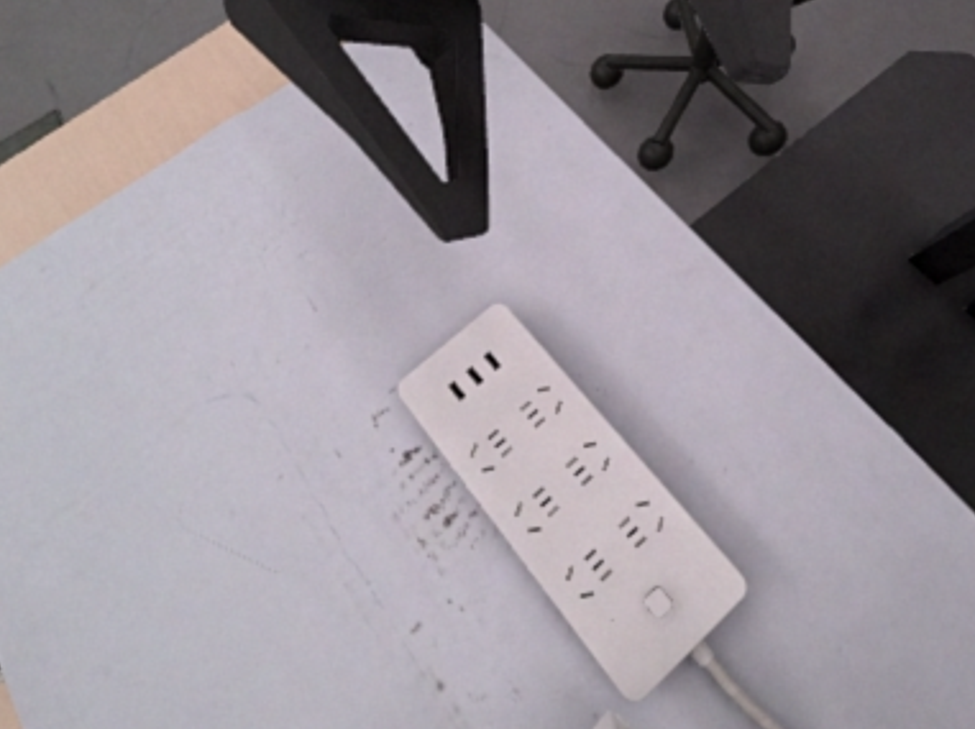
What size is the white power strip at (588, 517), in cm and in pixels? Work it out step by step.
True span: about 22.7 cm
Endpoints: (448, 341), (706, 664)
Span in the image = sqrt((706 - 448)^2 + (664 - 341)^2) = 413 px
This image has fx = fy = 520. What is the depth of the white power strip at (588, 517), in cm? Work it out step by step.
Distance from the camera = focal length * true span / span in the image = 520 * 22.7 / 413 = 28.6 cm
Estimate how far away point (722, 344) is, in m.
0.336
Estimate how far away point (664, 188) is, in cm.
105.5
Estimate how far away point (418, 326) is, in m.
0.356
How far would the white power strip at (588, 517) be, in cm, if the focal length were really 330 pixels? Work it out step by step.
Distance from the camera = focal length * true span / span in the image = 330 * 22.7 / 413 = 18.1 cm
